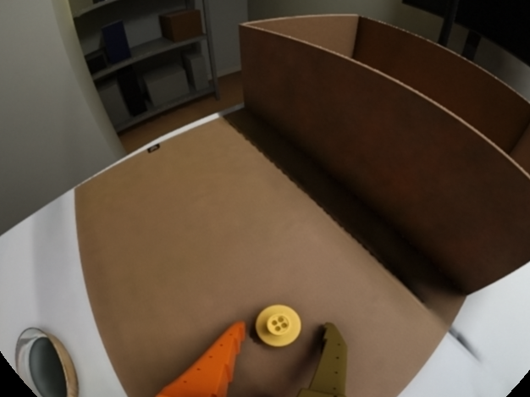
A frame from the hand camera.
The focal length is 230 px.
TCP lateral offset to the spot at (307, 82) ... Right by 30 millimetres.
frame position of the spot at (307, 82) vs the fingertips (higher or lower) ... Higher.
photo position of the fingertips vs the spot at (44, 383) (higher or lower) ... Higher.
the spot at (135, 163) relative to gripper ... Left by 138 millimetres, up by 91 millimetres and forward by 97 millimetres.
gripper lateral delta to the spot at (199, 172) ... Left by 63 millimetres.
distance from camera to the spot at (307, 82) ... 165 millimetres.
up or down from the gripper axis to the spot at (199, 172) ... Up.
